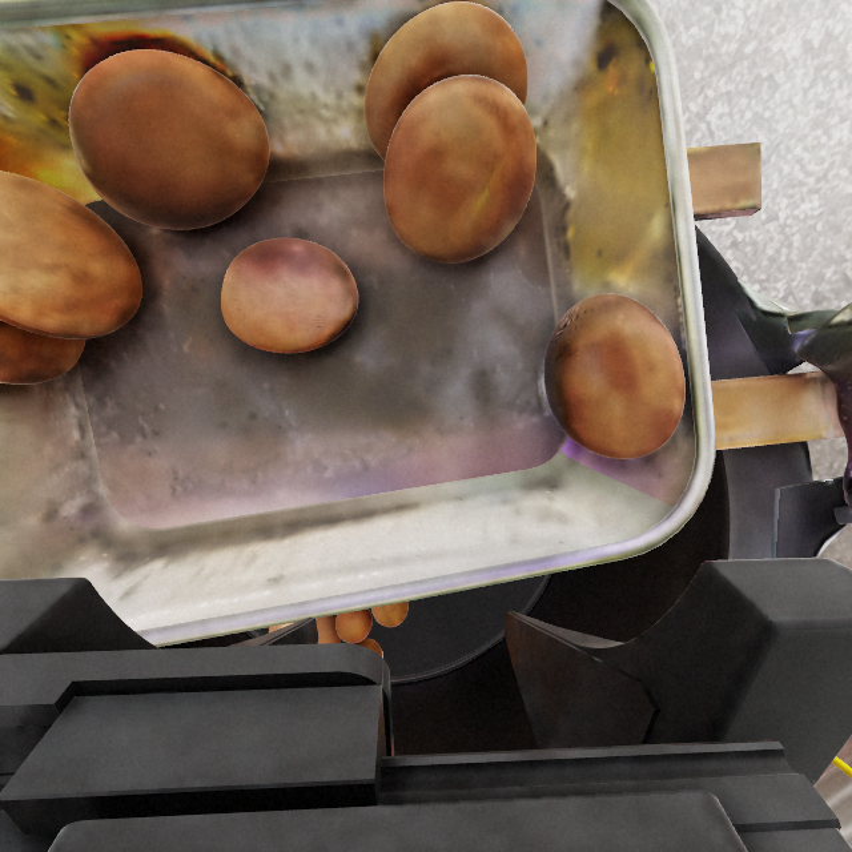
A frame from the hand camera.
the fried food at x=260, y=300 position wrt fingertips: 8 cm left, 11 cm up, 10 cm forward
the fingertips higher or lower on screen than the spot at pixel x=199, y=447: Lower
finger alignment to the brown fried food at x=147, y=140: 11 cm left, 18 cm up
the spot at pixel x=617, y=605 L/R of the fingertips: Right
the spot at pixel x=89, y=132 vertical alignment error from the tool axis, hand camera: 18 cm up
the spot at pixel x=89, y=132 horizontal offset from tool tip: 13 cm left
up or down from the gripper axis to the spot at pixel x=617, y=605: Down
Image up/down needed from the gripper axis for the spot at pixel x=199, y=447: Up
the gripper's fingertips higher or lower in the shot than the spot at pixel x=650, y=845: Higher
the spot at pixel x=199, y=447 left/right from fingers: 12 cm left
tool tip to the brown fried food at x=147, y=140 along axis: 10 cm
